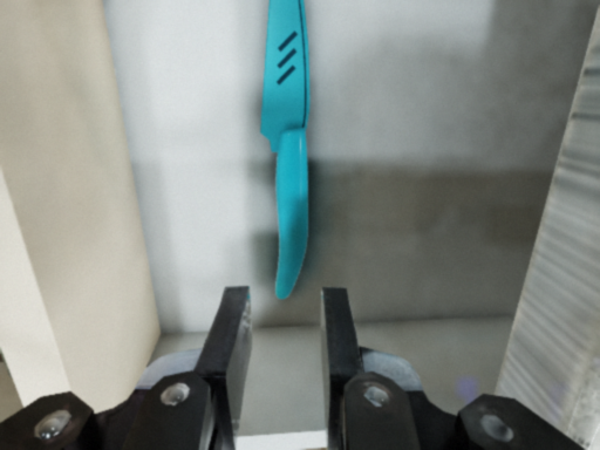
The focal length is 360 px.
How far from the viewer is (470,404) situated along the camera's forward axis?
0.061m

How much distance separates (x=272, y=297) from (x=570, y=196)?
177mm

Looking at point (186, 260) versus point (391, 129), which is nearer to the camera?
point (391, 129)

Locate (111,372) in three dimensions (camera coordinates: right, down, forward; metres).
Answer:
(-0.090, 0.070, 0.170)

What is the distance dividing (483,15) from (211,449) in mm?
224

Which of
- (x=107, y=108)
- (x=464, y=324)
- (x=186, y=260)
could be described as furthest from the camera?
(x=464, y=324)

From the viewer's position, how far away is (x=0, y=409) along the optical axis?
2.705 ft

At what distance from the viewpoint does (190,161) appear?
202mm

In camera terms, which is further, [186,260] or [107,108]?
[186,260]

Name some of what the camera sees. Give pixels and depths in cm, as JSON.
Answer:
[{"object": "cyan knife", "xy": [288, 229], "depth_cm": 20.7}]

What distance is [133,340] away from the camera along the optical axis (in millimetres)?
196

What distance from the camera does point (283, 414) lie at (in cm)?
18.4

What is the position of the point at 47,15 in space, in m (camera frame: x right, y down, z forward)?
(-0.091, -0.075, 0.128)

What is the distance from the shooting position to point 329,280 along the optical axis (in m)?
0.238

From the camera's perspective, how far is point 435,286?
24.7 centimetres

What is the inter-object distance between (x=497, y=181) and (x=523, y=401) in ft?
0.456

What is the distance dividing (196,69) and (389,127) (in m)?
0.110

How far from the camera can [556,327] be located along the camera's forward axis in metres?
0.109
